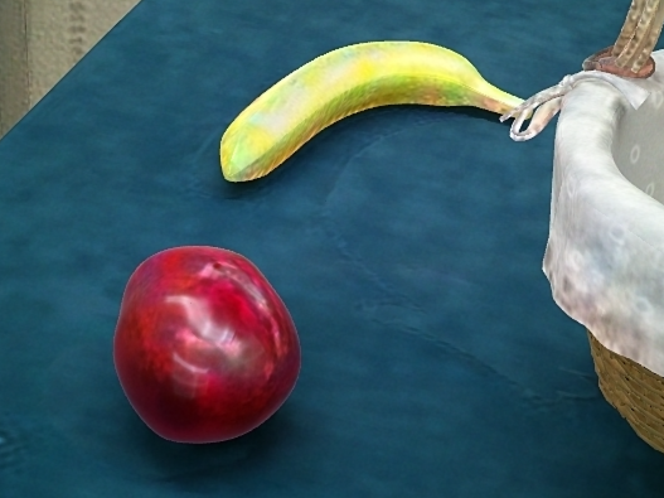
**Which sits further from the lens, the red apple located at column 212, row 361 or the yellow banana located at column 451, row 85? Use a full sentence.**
Between the red apple located at column 212, row 361 and the yellow banana located at column 451, row 85, the one that lies farther from the camera is the yellow banana.

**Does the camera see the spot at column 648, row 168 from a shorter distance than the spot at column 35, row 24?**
Yes

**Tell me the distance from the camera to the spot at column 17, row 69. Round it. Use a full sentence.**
From the lens, the spot at column 17, row 69 is about 1.79 m away.

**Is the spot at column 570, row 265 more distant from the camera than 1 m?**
No

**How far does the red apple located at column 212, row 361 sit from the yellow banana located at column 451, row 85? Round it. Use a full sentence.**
The straight-line distance between the yellow banana located at column 451, row 85 and the red apple located at column 212, row 361 is 0.37 m.

